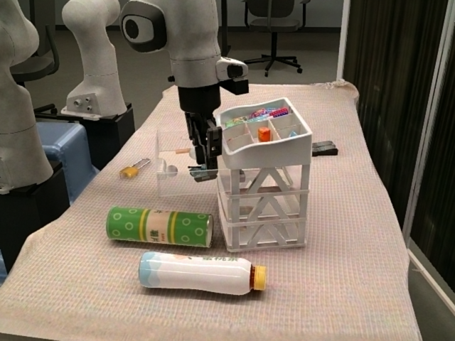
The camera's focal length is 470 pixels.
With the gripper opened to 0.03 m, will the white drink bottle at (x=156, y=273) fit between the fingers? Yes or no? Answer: no
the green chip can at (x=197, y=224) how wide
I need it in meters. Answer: The true width of the green chip can at (x=197, y=224) is 0.064 m.
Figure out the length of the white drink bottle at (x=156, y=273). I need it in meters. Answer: In the real world, the longest dimension of the white drink bottle at (x=156, y=273) is about 0.198 m.
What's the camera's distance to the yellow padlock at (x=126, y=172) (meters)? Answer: In camera coordinates, the yellow padlock at (x=126, y=172) has a depth of 1.202 m.
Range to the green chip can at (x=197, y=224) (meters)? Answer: The distance between the lens and the green chip can at (x=197, y=224) is 0.901 m.
